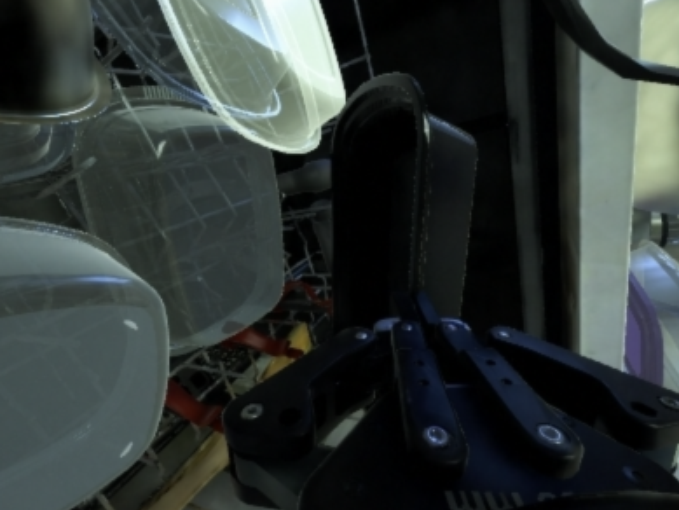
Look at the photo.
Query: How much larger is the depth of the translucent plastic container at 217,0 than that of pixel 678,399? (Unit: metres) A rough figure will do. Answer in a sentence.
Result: Depth-wise, the translucent plastic container at 217,0 exceeds pixel 678,399 by 0.15 meters.
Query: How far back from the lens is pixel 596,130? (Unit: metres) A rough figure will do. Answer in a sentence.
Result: The range from the camera to pixel 596,130 is 0.25 meters.
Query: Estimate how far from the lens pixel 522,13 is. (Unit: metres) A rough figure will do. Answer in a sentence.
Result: The z-distance from the camera to pixel 522,13 is 0.30 meters.
